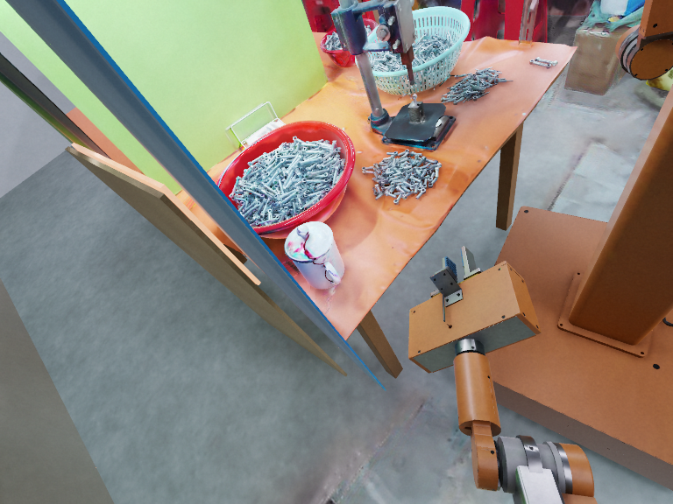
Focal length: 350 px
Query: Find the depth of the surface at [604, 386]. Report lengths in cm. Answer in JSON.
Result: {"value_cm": 77.4}
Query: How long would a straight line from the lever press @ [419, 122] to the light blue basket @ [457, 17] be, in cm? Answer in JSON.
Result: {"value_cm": 35.2}
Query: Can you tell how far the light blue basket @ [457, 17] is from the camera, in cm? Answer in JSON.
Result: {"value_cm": 91.9}
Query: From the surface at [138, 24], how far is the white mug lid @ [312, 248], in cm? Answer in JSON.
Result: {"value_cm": 67.1}
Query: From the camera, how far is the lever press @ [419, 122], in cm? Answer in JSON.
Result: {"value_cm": 82.1}
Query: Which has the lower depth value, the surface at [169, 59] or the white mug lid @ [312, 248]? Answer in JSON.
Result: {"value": "white mug lid @ [312, 248]"}
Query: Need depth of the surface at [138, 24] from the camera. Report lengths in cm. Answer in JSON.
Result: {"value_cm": 77.7}
